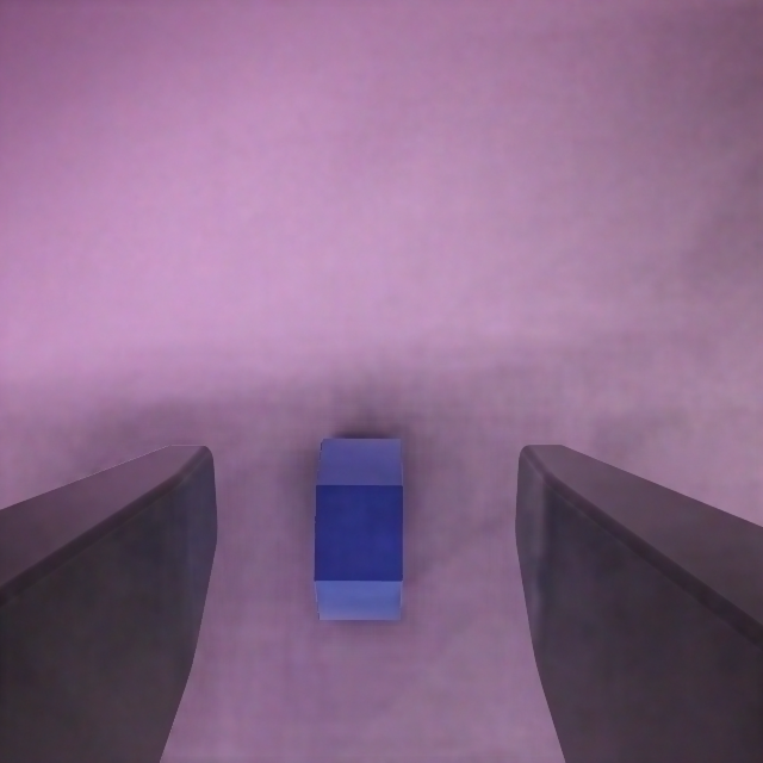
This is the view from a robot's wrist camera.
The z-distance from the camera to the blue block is 3.5 inches.
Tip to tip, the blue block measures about 0.8 inches.
